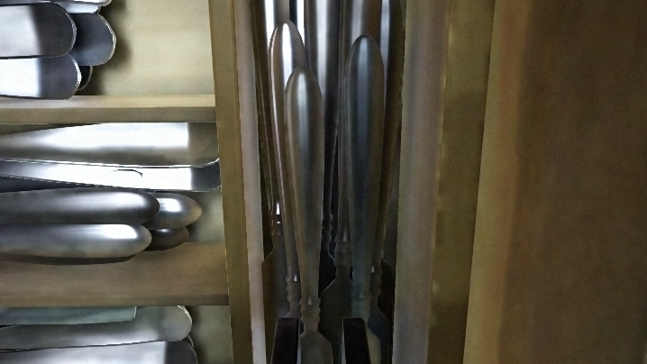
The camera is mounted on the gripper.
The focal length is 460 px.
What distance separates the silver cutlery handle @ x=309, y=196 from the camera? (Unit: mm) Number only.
176
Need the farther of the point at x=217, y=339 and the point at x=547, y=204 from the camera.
point at x=217, y=339
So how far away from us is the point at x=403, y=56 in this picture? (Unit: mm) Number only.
188
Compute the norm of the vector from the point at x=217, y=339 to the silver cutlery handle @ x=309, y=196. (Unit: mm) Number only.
97
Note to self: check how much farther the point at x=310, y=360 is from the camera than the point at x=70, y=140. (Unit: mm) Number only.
26
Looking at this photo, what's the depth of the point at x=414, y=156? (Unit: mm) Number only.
171
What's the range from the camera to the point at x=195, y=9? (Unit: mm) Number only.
182
